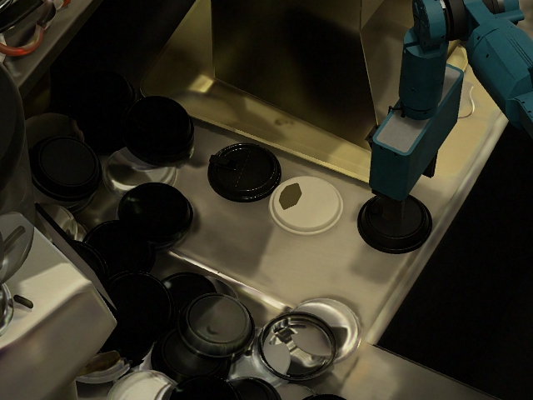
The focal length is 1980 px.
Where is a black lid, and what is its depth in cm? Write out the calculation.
Location: (166, 135)
Opposite edges: (120, 125), (194, 125)
Apparent size = 194 − 120 = 74 px
Actual size ≈ 9.1 cm
Depth = focal length × actual size / apparent size = 1980 × 9.1 / 74 = 243.5 cm
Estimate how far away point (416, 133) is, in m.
2.167
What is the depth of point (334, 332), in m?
2.267
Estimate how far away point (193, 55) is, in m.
2.528
